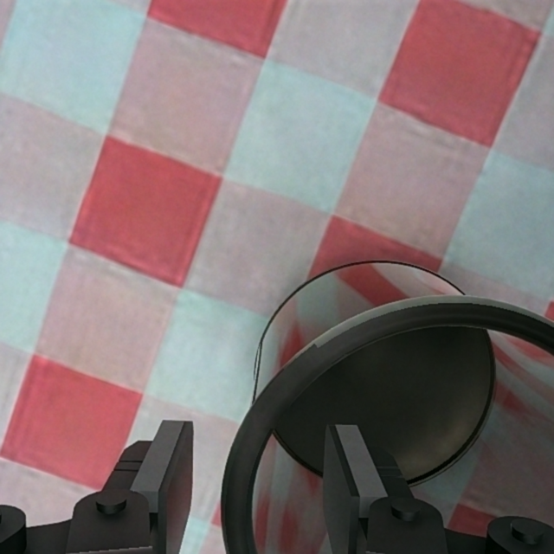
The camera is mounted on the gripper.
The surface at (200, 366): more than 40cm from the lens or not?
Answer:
No.
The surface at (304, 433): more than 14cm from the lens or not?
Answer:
Yes.
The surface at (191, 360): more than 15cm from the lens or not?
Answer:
Yes.
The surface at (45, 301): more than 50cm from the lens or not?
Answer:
No.
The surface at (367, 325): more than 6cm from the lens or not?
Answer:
Yes.
